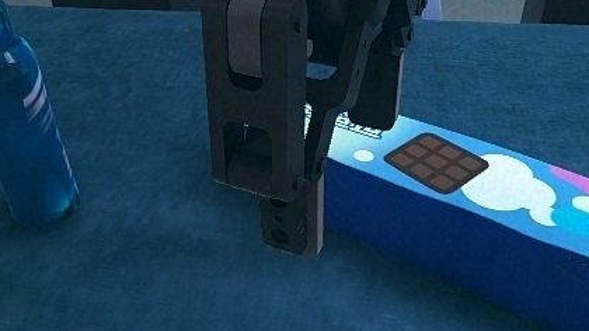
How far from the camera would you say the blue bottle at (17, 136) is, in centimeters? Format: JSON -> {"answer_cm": 32.1}
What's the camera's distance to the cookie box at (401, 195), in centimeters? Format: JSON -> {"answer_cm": 31.4}
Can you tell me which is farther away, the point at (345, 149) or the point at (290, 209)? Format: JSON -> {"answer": "point at (345, 149)"}
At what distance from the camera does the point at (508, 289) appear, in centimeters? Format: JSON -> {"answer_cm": 30.7}
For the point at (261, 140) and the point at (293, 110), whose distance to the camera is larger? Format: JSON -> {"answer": "point at (261, 140)"}
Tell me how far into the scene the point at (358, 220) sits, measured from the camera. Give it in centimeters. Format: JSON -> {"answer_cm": 34.1}
